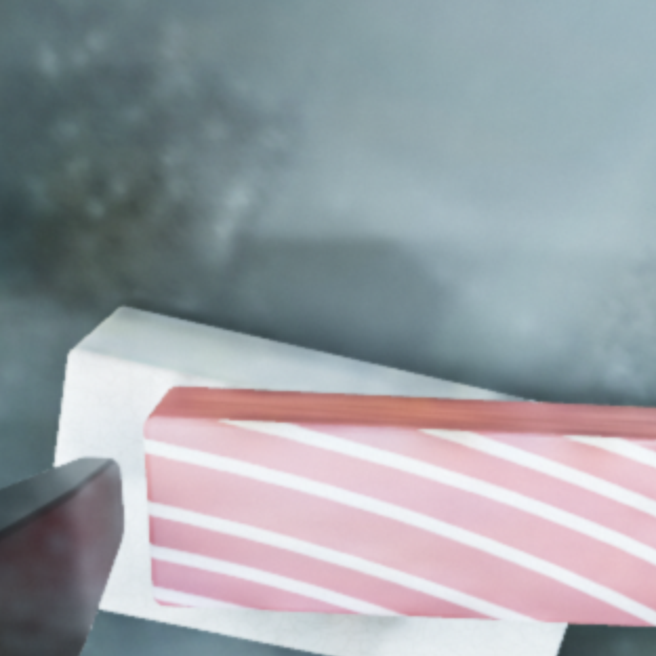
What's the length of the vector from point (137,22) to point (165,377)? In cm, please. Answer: 4.6 cm.
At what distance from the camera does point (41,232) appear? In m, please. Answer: 0.133 m.
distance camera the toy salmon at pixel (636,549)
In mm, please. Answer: 103 mm.
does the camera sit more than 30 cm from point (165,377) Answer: No.
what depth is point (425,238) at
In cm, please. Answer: 12.7 cm.
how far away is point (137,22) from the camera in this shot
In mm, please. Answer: 123 mm.
